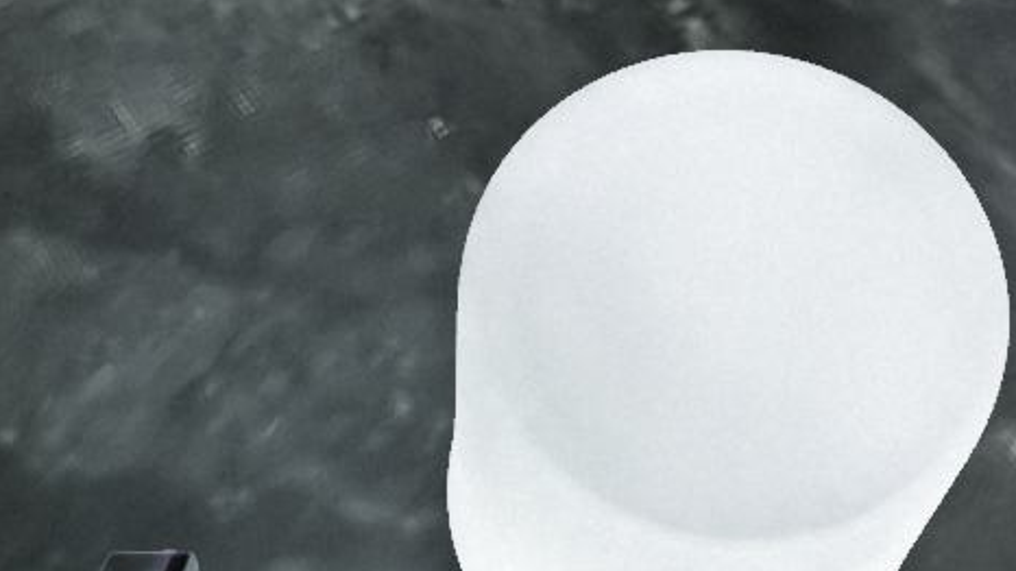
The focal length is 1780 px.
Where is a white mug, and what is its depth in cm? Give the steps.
Location: (637, 304)
Endpoints: (458, 291), (930, 517)
Apparent size = sqrt((930 - 458)**2 + (517 - 291)**2) = 523 px
Actual size ~ 5.9 cm
Distance = focal length * actual size / apparent size = 1780 * 5.9 / 523 = 20.1 cm
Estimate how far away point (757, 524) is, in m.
0.19
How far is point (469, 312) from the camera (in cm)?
19.9
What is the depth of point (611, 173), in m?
0.21
